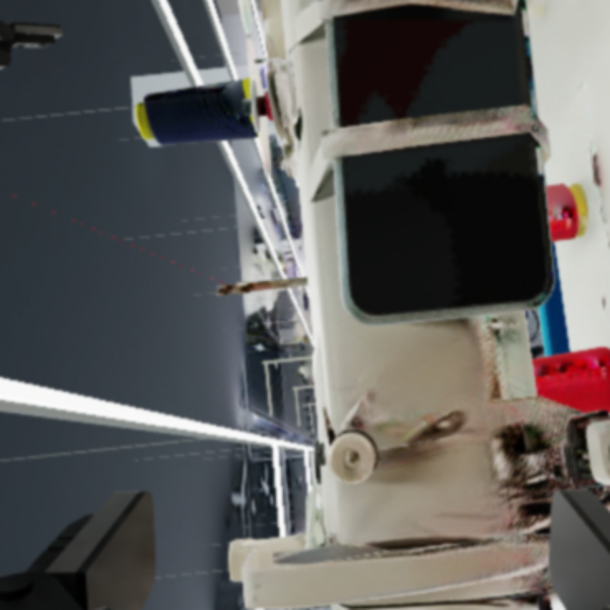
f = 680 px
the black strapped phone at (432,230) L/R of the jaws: right
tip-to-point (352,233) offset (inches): right: 0, up: 2, forward: 3
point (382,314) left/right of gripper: right
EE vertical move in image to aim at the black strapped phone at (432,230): up
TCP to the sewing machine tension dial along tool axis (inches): 3
